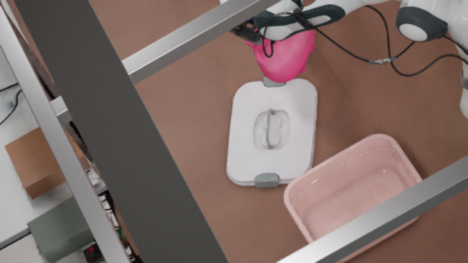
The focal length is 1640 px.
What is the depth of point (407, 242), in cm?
424.3
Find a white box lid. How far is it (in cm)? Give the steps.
Pixel: (284, 115)
Edges: (229, 129), (315, 135)
Span in pixels = sqrt((315 - 229)^2 + (135 - 129)^2) = 86 px
Real span ≈ 24.6 cm
Distance = focal length * real span / span in pixels = 1640 * 24.6 / 86 = 469.1 cm
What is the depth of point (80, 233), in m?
4.45
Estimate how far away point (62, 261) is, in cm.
449.7
